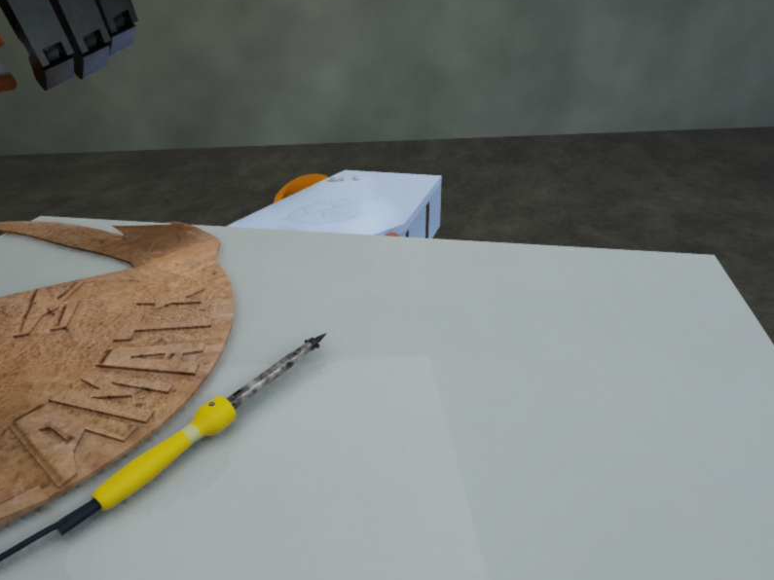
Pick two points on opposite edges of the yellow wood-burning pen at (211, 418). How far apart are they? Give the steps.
Real size: about 23.2 cm
Edges: (56, 528), (320, 341)
Size in the image = sqrt((320 - 56)^2 + (528 - 341)^2) = 324 px
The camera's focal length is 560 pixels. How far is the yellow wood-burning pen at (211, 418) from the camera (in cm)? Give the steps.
Depth = focal length * real size / size in the image = 560 * 23.2 / 324 = 40.1 cm
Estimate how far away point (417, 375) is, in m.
0.470
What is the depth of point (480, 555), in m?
0.323
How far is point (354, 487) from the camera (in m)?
0.368
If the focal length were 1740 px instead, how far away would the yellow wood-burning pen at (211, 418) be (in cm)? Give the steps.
Depth = focal length * real size / size in the image = 1740 * 23.2 / 324 = 124.6 cm
